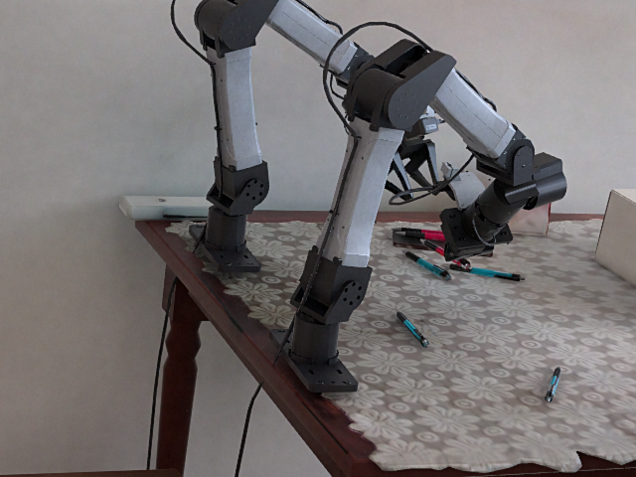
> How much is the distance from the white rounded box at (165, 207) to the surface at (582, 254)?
around 2.4 ft
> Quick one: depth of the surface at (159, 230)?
around 10.0 ft
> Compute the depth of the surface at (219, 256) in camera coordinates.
around 9.5 ft
